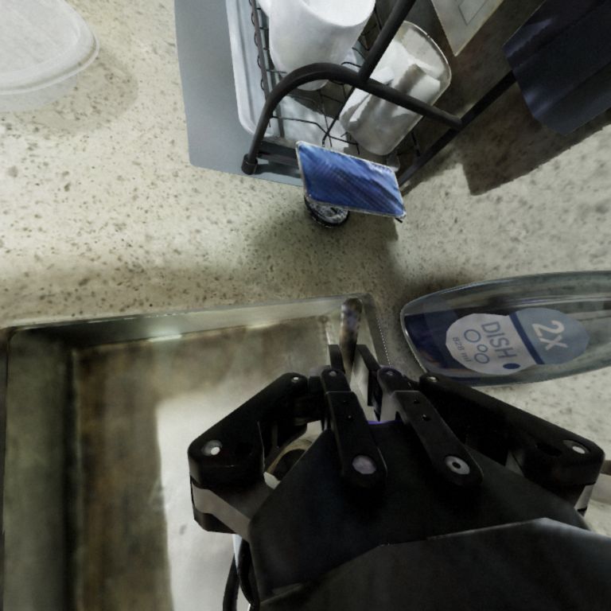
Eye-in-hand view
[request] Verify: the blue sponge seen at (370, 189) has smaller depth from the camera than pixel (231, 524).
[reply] no
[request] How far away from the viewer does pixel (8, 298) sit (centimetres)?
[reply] about 20.6 cm
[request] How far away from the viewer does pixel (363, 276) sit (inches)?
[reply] about 14.7 in
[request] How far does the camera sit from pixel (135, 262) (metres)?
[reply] about 0.251 m
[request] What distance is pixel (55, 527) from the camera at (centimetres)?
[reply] about 25.4 cm
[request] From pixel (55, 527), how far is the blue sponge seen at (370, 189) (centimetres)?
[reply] about 49.3 cm
